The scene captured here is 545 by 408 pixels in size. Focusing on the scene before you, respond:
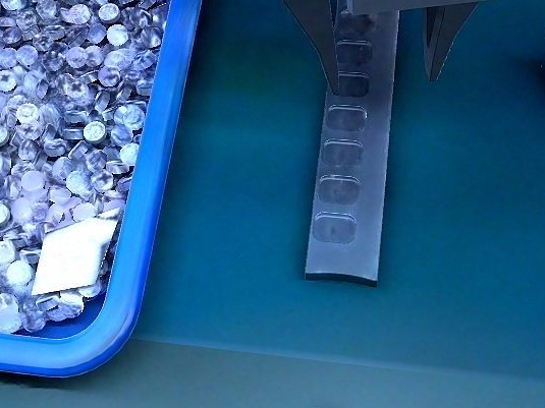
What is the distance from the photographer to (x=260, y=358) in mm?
373

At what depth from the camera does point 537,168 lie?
399mm

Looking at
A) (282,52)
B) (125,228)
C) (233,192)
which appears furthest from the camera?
(282,52)

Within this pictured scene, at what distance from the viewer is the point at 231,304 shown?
38.4 centimetres

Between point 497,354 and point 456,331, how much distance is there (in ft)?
0.065

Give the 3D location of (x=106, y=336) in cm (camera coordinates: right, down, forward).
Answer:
(-7.2, 5.7, 34.9)

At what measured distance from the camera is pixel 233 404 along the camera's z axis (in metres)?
0.365

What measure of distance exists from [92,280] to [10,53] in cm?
15.0

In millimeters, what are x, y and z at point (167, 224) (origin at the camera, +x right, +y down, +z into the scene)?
(-53, 10, 403)

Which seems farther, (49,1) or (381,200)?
(49,1)

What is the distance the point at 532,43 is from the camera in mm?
428

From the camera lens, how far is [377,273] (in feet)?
1.225

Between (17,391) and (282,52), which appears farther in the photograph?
(282,52)

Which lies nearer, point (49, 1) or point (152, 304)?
point (152, 304)

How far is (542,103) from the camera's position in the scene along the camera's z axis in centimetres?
41.3

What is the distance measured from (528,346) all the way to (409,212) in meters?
0.081

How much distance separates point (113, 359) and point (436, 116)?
0.201 meters

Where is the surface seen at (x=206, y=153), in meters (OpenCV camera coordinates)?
(-0.034, -0.026, 0.418)

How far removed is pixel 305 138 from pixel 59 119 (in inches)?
5.10

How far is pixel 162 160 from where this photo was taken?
1.255ft

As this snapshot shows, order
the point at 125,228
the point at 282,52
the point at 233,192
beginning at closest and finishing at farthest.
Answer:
the point at 125,228
the point at 233,192
the point at 282,52

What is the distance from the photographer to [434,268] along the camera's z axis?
15.08 inches

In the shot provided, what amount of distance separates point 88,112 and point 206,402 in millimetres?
164
